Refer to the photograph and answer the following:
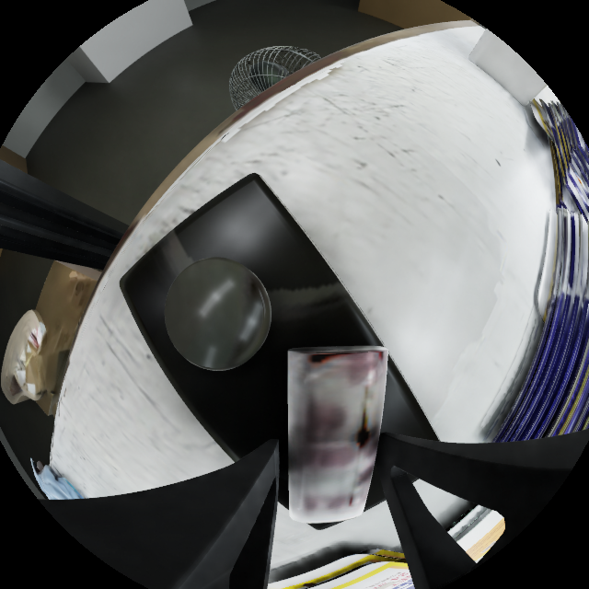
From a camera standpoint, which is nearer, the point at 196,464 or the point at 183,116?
the point at 196,464

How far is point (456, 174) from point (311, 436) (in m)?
0.134

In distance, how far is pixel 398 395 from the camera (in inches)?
2.82

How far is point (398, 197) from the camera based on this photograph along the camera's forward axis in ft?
0.277

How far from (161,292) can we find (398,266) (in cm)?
9.2

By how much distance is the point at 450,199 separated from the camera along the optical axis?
0.084 metres

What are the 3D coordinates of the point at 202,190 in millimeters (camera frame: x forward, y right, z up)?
(86, -40, 45)

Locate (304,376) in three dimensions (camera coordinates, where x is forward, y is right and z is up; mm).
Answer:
(60, 3, -23)

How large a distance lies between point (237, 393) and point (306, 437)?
0.029 meters

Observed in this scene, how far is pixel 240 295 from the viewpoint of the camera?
65 millimetres

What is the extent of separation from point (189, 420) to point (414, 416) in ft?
0.306

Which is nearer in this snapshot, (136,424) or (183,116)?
(136,424)

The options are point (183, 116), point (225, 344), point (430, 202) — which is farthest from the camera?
point (183, 116)

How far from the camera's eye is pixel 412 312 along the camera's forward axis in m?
0.082

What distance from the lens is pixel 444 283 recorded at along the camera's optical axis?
82mm

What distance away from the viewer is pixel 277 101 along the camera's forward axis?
0.088m

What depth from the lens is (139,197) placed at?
879 mm
